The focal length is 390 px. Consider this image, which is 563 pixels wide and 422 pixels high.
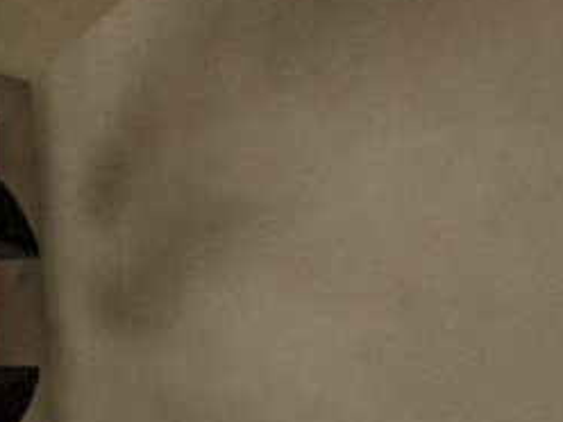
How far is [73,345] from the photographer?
0.214 m

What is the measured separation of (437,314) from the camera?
12.6cm

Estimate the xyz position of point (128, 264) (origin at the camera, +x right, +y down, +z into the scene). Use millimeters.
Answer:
(-83, 28, 194)

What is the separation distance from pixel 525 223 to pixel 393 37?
6.5 cm

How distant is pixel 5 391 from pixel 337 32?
17.4 cm

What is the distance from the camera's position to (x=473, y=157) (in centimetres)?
12.9

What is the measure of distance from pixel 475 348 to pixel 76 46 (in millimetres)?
249

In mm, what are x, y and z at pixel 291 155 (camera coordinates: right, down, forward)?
(0, -18, 155)

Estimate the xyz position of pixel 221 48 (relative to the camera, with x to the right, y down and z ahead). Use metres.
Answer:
(-0.029, -0.064, 0.177)

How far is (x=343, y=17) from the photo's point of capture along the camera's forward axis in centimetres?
15.2

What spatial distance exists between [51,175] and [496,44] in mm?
232

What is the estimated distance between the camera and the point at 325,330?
0.459ft

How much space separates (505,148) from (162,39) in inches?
5.78

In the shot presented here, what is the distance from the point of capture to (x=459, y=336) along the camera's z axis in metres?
0.123

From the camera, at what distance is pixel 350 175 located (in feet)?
0.472

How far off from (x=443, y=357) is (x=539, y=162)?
0.054 m

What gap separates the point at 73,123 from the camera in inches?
9.06

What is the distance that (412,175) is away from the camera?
13.5cm
